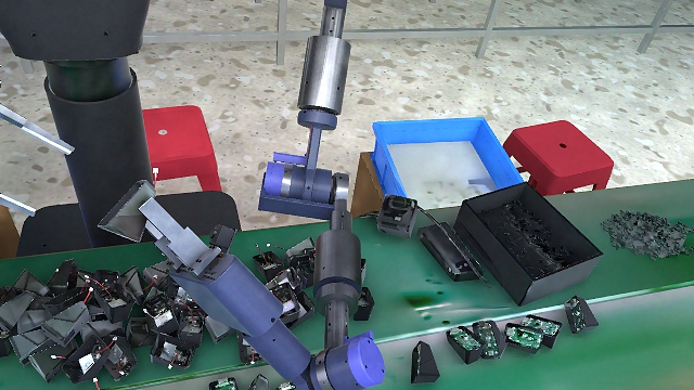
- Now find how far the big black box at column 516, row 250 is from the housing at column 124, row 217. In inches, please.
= 31.0
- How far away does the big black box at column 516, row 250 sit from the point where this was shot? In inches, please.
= 43.2
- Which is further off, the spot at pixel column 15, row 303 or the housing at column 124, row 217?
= spot at pixel column 15, row 303
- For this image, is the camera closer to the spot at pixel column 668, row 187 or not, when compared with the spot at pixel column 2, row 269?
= no
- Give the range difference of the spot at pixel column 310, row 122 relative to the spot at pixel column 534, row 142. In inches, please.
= -42.4
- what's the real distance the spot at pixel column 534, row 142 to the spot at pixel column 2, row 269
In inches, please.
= 66.5
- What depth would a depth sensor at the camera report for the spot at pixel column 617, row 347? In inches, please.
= 40.2
